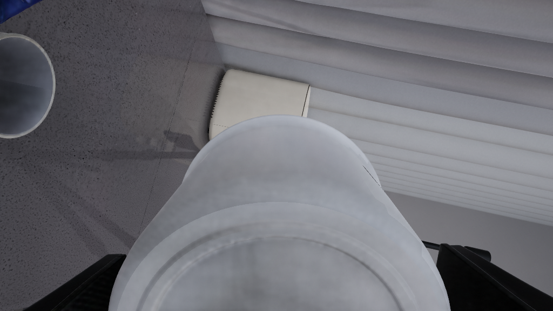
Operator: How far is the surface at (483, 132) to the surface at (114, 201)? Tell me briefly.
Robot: 112.7 centimetres or so.
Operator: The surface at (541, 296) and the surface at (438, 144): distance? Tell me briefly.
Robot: That's roughly 144.4 centimetres.
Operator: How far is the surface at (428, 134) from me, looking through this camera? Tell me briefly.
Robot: 138.6 centimetres, roughly.
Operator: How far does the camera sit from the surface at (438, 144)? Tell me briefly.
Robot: Maybe 140.7 centimetres.
